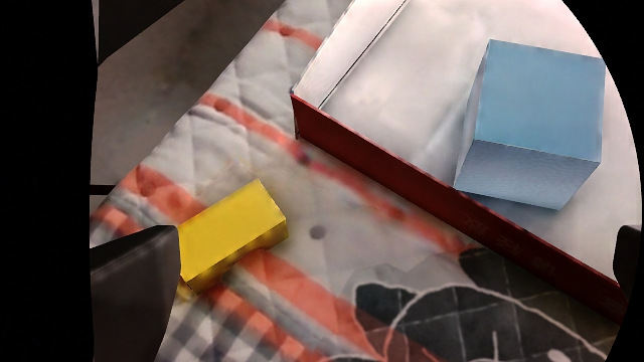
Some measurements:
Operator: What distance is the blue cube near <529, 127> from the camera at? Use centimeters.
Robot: It's roughly 29.1 cm from the lens.
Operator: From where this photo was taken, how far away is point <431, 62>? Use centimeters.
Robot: It's about 37.9 cm away.
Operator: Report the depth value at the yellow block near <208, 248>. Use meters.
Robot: The yellow block near <208, 248> sits about 0.306 m away.
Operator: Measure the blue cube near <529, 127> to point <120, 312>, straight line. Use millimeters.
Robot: That's roughly 242 mm.
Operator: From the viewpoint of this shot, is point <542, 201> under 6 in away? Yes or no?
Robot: No
